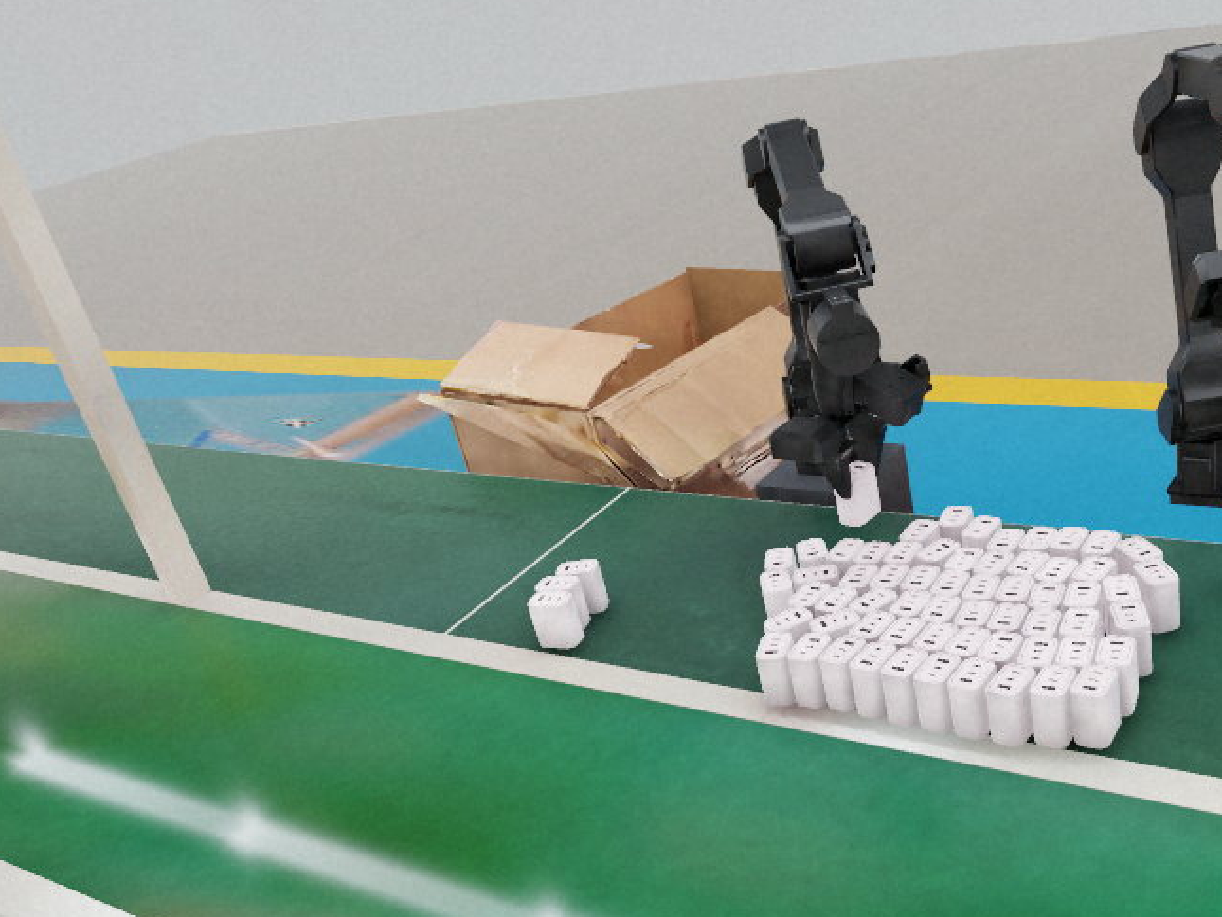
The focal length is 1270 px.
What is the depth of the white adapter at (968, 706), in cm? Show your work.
Actual size ≈ 6.6 cm
Endpoints: (965, 736), (974, 657)
Size in the image = √((974 − 965)² + (736 − 657)²) = 80 px
Distance = focal length × actual size / size in the image = 1270 × 6.6 / 80 = 104.8 cm
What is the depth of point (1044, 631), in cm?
108.3
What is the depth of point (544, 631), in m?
1.304
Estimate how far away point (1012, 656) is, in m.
1.064
